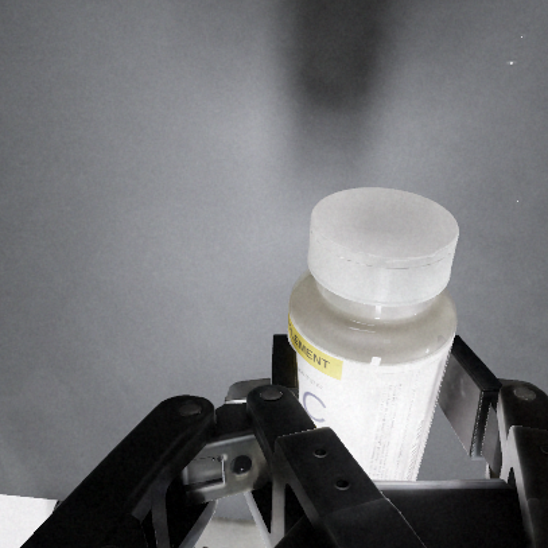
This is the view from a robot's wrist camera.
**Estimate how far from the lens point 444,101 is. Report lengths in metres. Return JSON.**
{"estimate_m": 0.279}

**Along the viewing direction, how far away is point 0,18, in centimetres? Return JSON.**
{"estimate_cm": 26.1}

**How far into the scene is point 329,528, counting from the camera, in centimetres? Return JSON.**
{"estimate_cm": 7.6}

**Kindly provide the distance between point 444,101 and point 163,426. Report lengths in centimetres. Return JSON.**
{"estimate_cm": 24.1}

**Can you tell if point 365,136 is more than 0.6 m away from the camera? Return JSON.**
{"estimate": false}

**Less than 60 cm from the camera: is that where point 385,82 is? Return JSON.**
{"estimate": true}

